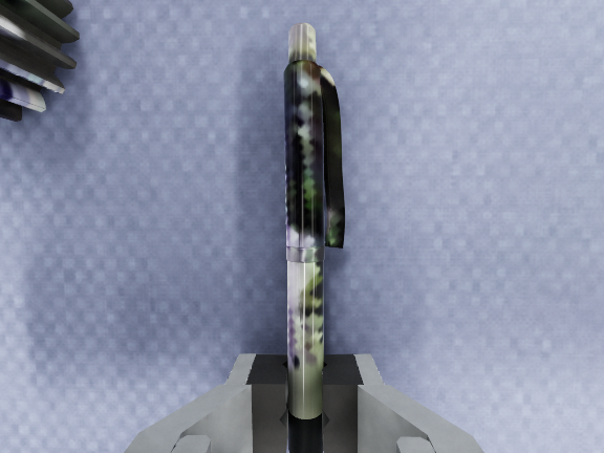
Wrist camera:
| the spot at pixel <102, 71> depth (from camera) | 0.089 meters |
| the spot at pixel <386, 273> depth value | 0.091 meters |
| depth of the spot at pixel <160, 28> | 0.087 meters |
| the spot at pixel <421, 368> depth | 0.092 meters |
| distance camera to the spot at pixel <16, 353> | 0.097 meters |
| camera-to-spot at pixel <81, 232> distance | 0.093 meters |
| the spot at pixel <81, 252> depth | 0.093 meters |
